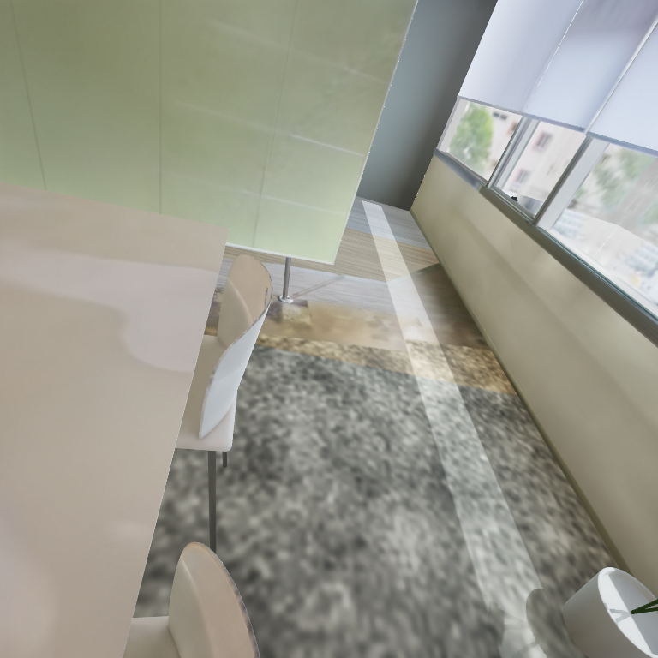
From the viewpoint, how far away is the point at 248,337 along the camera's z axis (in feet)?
2.465

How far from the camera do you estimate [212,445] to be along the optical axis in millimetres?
881

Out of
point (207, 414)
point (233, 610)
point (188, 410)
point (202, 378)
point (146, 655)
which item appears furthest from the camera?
point (202, 378)

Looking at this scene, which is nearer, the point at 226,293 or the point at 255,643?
the point at 255,643

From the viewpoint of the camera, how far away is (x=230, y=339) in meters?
1.110

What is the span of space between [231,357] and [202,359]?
0.385 meters

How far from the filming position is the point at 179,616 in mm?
550

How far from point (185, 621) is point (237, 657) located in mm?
202

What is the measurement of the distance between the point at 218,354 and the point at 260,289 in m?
0.299

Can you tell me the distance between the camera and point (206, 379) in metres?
1.022

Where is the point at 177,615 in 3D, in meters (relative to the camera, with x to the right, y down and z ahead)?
(-0.235, 0.445, 0.555)

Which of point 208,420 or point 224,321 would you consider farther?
point 224,321

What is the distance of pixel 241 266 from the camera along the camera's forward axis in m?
1.007

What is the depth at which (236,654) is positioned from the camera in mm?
391

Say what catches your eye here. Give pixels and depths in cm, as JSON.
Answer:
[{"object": "seat", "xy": [215, 433], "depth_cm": 90.0}]

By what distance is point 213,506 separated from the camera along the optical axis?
43.42 inches

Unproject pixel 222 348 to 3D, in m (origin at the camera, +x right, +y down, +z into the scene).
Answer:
(-0.340, 0.061, 1.137)

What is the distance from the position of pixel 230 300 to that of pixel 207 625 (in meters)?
0.782
